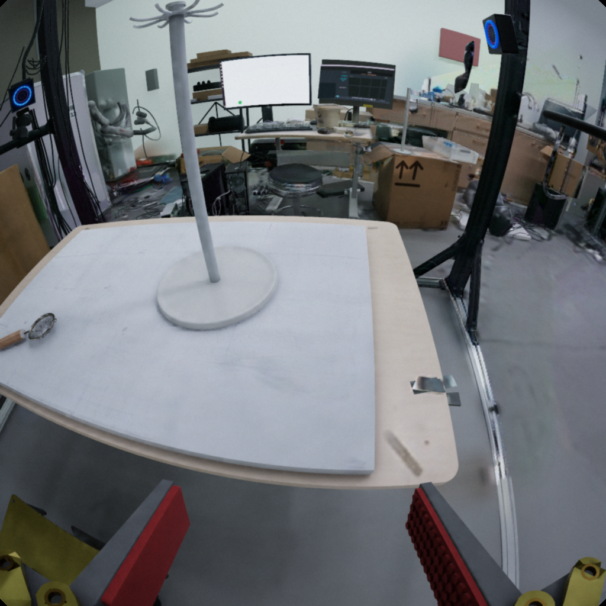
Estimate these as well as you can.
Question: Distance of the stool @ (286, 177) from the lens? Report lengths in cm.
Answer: 144.8 cm.

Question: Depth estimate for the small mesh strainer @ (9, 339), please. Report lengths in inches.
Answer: 13.8 in.

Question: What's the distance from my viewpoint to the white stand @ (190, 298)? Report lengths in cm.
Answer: 44.1 cm.

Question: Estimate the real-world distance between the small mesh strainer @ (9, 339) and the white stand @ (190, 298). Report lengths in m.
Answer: 0.394 m.

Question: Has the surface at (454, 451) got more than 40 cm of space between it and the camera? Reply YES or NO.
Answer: NO.

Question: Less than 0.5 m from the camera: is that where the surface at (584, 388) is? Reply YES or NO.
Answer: NO.

